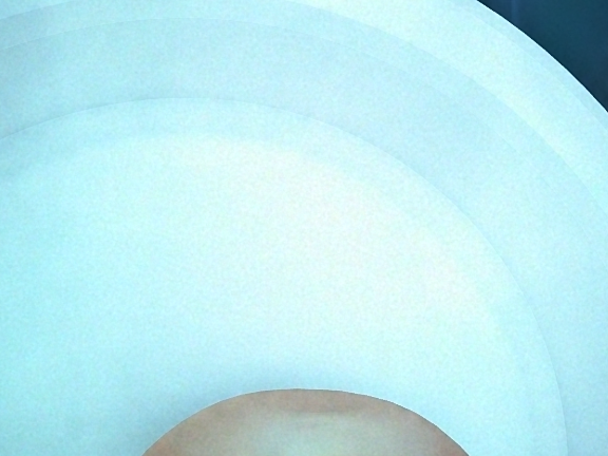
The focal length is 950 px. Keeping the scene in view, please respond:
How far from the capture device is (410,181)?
0.182 metres

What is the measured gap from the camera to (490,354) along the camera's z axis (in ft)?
0.618

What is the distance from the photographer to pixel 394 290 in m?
0.183

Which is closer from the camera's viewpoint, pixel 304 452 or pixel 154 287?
pixel 304 452

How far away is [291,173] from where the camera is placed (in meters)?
0.178

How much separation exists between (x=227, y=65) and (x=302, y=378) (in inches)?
2.36

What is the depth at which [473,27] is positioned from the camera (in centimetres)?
16.6

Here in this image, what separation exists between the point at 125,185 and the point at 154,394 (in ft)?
0.127

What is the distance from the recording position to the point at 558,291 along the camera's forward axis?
0.603 ft

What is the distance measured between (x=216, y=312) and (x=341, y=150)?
38mm

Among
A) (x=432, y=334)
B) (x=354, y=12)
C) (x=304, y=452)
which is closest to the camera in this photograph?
(x=304, y=452)

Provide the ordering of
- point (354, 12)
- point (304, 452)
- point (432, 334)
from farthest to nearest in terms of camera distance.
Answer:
1. point (432, 334)
2. point (354, 12)
3. point (304, 452)

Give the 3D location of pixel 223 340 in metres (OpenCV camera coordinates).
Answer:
(-0.015, 0.021, 0.177)

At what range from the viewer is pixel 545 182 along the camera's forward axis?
0.174m

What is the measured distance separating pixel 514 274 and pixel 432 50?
49mm

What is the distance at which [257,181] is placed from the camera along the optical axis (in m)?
0.176

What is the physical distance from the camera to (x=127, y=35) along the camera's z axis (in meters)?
0.159

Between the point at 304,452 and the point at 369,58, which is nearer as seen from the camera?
the point at 304,452

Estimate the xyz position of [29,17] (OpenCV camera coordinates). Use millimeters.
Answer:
(-44, -34, 151)

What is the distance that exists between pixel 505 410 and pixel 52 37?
111 millimetres

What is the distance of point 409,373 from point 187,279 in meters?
0.047

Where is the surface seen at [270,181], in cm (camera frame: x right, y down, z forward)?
(-0.6, -0.9, 17.7)
